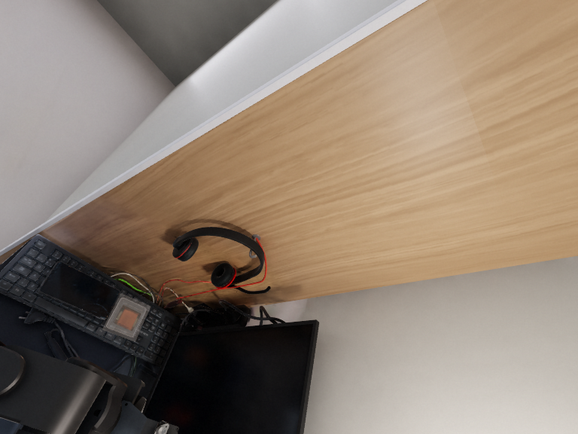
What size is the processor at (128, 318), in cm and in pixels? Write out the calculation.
Actual size ≈ 8.3 cm
Edge pixels: (111, 311), (142, 324)
Size in pixels = √((142 - 111)² + (324 - 311)²) = 34 px
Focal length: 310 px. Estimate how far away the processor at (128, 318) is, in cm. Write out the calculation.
Distance from the camera = focal length × actual size / size in pixels = 310 × 8.3 / 34 = 75.7 cm
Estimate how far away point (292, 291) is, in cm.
74.2
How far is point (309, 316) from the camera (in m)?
0.713
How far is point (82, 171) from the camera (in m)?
1.549
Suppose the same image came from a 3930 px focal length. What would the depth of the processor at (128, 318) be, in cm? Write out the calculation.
Distance from the camera = focal length × actual size / size in pixels = 3930 × 8.3 / 34 = 959.4 cm
